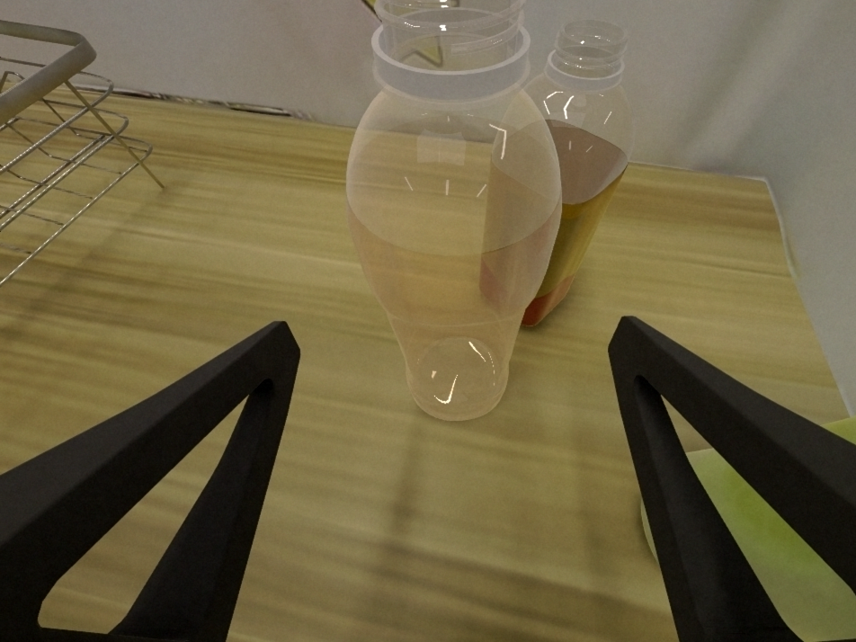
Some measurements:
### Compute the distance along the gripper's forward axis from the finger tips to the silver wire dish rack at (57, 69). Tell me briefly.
About 0.213 meters along the axis.

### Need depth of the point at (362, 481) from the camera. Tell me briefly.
Roughly 0.195 meters from the viewpoint.

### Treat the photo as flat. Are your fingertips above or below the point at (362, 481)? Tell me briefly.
In the photo, the fingertips are above the point at (362, 481).

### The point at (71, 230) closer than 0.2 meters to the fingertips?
No

